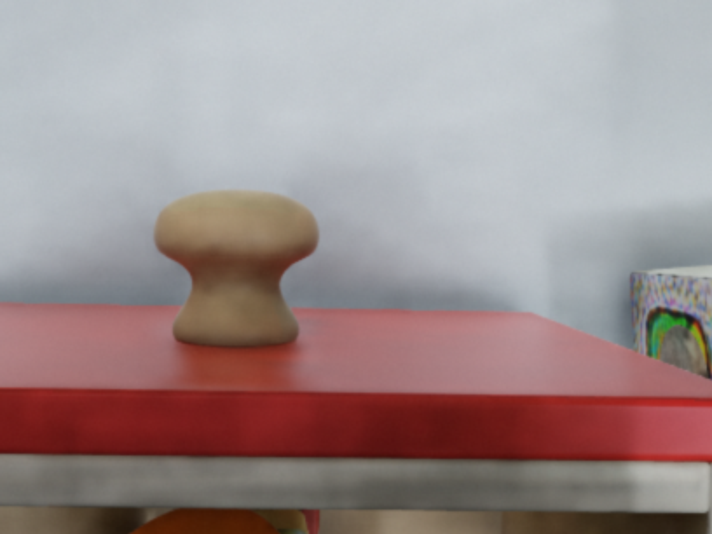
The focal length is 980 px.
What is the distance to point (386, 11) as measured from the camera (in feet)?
0.628

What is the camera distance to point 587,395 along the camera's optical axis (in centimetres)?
11.1

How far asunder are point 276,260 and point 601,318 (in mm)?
89

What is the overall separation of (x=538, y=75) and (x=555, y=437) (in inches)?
4.09

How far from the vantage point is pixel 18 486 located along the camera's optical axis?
0.102 meters

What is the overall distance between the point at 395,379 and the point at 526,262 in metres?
0.088

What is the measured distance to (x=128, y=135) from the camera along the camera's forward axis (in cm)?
18.7

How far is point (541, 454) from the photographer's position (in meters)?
0.109

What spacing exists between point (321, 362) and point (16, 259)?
0.285 feet

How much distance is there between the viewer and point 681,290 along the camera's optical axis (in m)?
0.178

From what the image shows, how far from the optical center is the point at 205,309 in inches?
5.36

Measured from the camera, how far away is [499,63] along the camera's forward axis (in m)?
0.195

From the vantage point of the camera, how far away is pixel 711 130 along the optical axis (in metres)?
0.201

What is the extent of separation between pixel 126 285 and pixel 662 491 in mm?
112

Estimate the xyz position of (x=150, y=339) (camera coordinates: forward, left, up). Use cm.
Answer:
(14.1, 3.0, -1.0)

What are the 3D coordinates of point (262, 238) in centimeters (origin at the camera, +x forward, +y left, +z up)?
(13.1, 1.3, 0.4)

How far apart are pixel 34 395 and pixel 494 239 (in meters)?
0.115

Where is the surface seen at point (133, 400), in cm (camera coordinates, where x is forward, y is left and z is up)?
(10.3, 2.4, -1.4)
